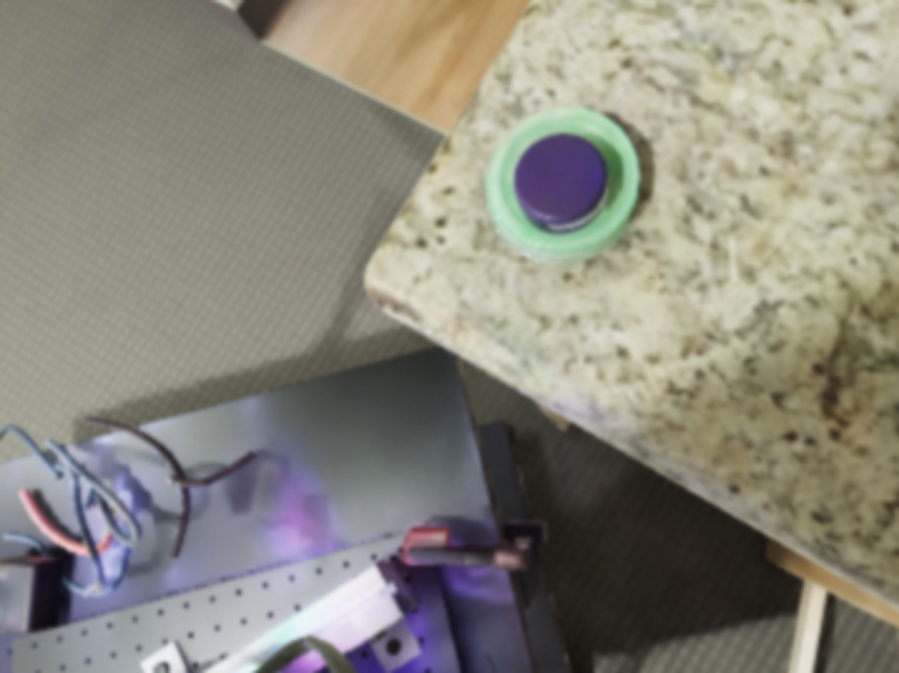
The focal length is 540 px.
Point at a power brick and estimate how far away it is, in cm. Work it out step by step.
Position in the image: (21, 583)
Edge pixels: (20, 632), (26, 557)
Apparent span = sqrt((26 - 20)^2 + (632 - 557)^2) = 75 px
True span: about 6.4 cm
Distance = focal length * true span / apparent span = 540 * 6.4 / 75 = 46.1 cm
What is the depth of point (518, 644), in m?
0.46
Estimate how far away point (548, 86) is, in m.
0.27
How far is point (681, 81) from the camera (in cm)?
25.9
